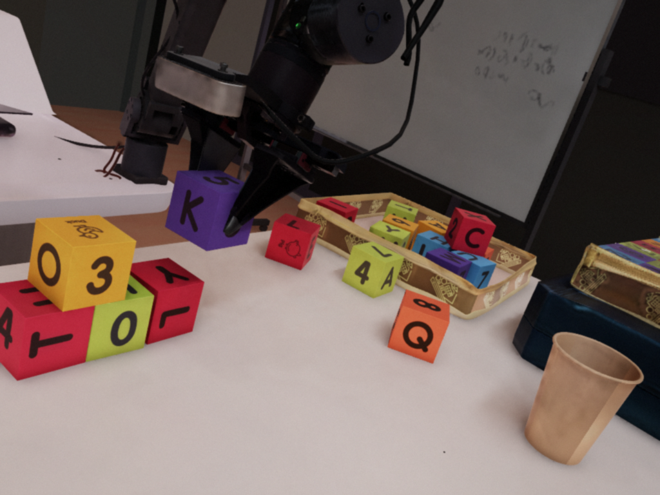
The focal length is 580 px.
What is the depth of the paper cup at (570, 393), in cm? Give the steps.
Actual size ≈ 11.3 cm
Endpoints: (531, 445), (607, 345)
Size in pixels = √((607 - 531)² + (445 - 345)²) = 126 px
Depth = focal length × actual size / size in pixels = 580 × 11.3 / 126 = 52.0 cm
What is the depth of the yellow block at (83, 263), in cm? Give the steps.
Actual size ≈ 7.0 cm
Endpoints: (31, 256), (130, 270)
Size in pixels = √((130 - 31)² + (270 - 256)²) = 100 px
Depth = focal length × actual size / size in pixels = 580 × 7.0 / 100 = 40.6 cm
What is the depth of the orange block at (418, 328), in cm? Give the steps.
Actual size ≈ 6.8 cm
Endpoints: (409, 355), (430, 297)
Size in pixels = √((430 - 409)² + (355 - 297)²) = 62 px
Depth = focal length × actual size / size in pixels = 580 × 6.8 / 62 = 63.6 cm
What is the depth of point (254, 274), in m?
0.68
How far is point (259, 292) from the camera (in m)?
0.64
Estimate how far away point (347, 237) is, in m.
0.82
